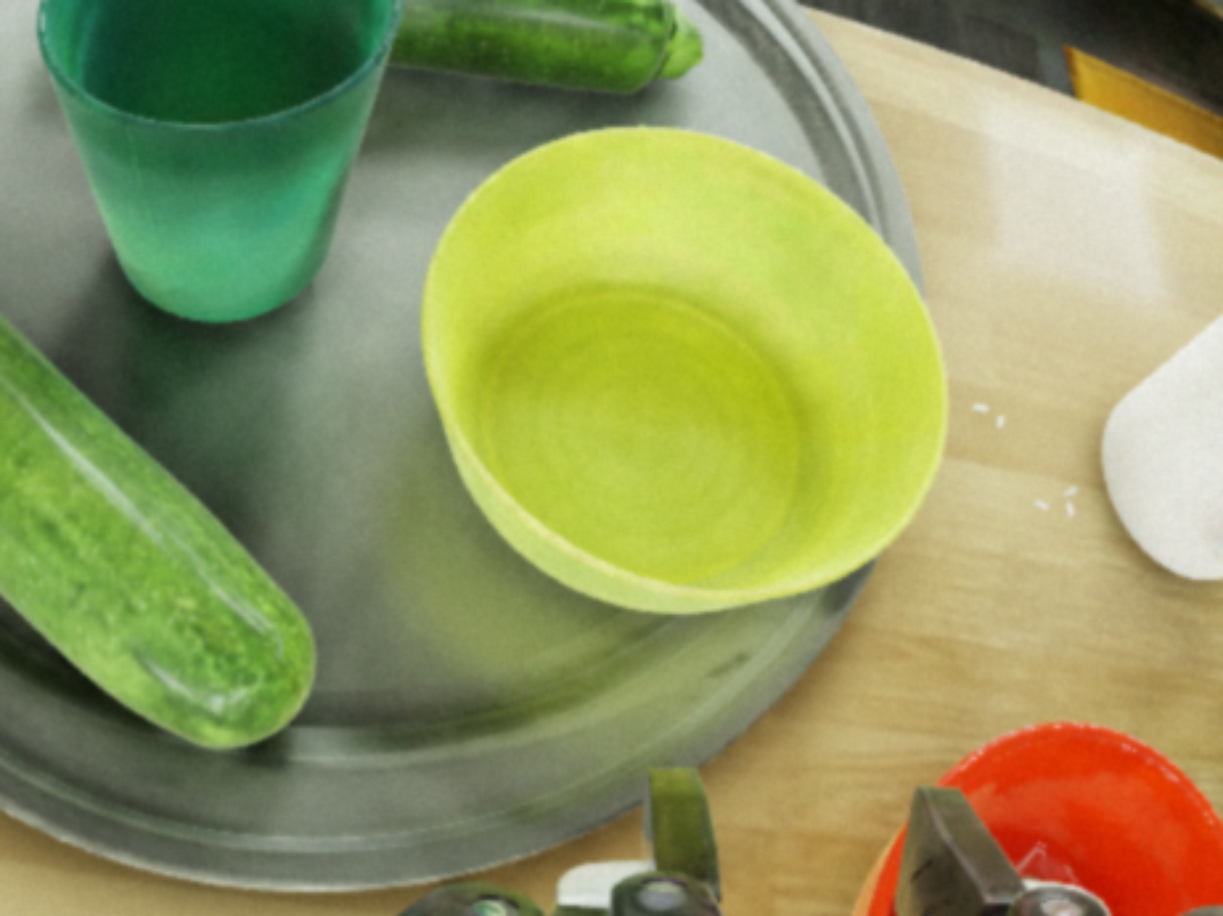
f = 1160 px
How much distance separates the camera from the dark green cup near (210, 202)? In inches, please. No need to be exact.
8 inches
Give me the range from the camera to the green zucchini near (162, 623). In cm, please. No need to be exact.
20 centimeters
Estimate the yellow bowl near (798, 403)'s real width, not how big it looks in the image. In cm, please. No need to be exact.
12 centimeters
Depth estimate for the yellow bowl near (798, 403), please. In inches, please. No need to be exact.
12 inches
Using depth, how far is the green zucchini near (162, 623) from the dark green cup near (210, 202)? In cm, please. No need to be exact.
8 centimeters
